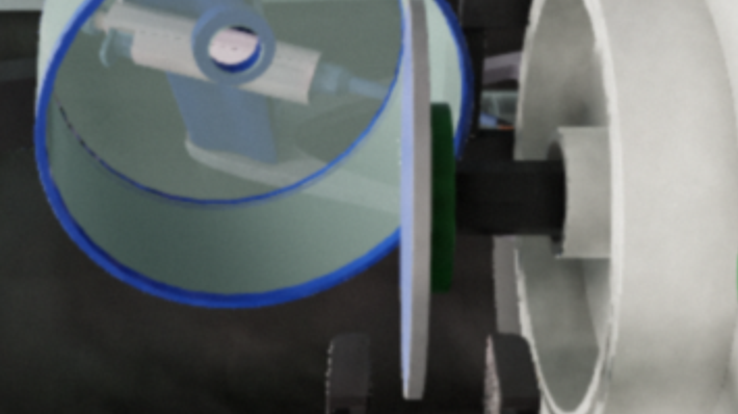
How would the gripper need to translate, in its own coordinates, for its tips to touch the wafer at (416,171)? 0.2 cm to the left, then 3.2 cm up, then 2.9 cm forward
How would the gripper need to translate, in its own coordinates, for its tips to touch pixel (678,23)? 5.7 cm to the right, then 6.0 cm up, then 4.5 cm forward
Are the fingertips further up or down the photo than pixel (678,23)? down
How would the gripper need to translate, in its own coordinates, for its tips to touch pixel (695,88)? 5.7 cm to the right, then 5.0 cm up, then 3.0 cm forward
